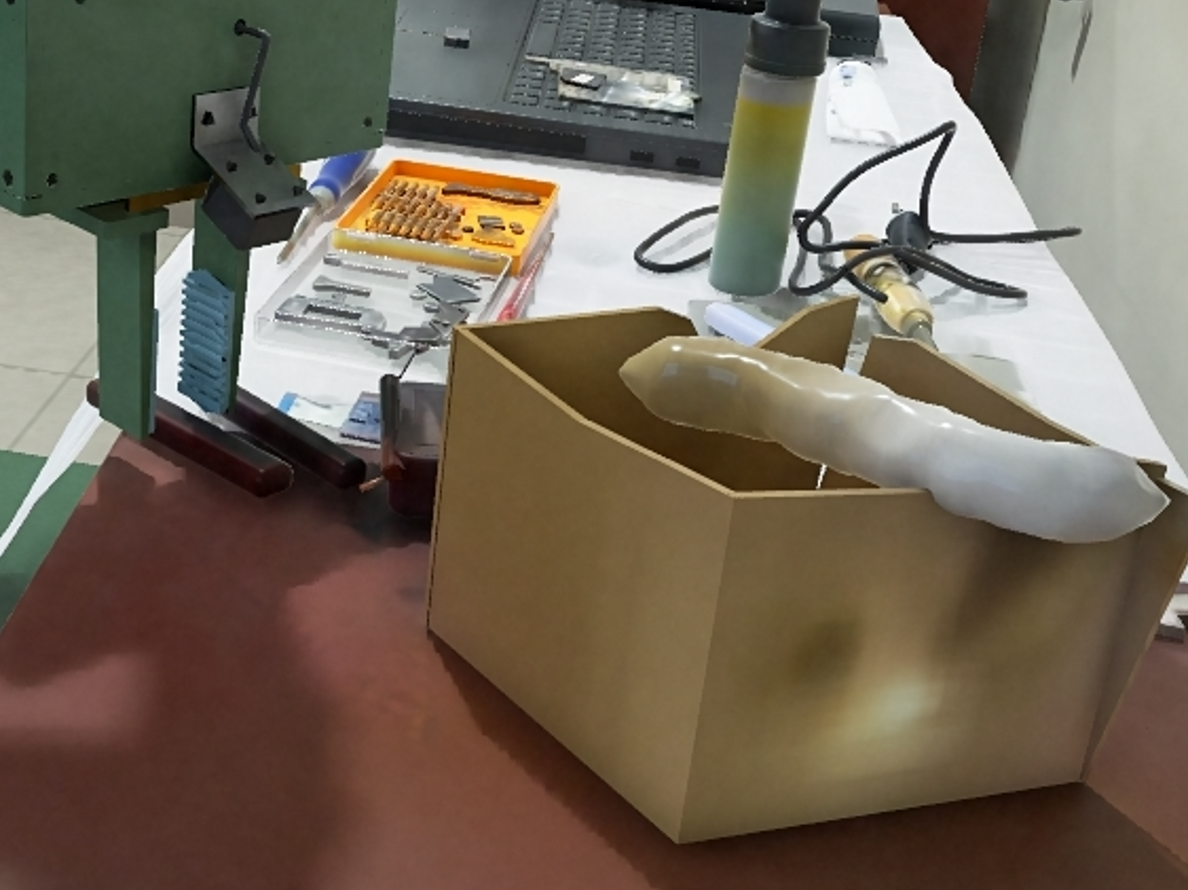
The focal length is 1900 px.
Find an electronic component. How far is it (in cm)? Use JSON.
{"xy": [605, 87], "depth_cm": 110.0}
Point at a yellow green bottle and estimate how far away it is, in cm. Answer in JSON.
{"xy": [743, 258], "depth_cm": 86.5}
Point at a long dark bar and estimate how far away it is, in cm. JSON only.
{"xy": [218, 455], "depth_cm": 65.2}
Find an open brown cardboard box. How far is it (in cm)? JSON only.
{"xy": [1015, 548], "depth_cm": 48.7}
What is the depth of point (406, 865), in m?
0.471
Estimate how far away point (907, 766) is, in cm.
50.4
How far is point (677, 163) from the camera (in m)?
1.039
